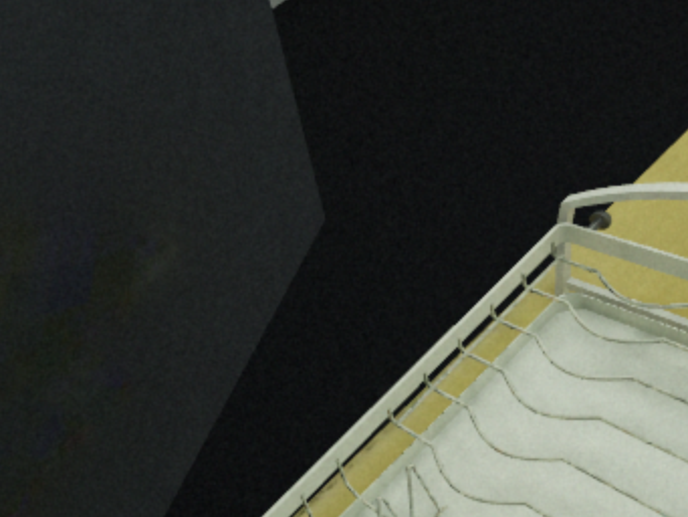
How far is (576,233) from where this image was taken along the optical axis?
562mm

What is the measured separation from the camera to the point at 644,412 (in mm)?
520

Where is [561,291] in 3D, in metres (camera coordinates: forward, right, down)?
(0.617, 0.147, 0.023)

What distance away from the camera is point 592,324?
0.577 m

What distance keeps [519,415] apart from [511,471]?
4.2 centimetres

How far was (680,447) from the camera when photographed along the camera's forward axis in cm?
50.0

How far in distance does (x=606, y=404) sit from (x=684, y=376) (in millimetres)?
50

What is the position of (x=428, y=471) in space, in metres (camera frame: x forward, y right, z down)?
(0.505, 0.045, 0.131)

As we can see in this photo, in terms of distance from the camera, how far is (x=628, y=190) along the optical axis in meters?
0.524

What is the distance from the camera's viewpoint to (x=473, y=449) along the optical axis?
514 mm

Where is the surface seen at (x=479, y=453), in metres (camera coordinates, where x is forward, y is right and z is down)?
(0.511, 0.075, 0.119)

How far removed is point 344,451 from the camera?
1.503 feet

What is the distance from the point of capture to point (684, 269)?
1.727 feet

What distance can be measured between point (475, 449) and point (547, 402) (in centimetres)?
5.7

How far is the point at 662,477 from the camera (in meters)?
0.487
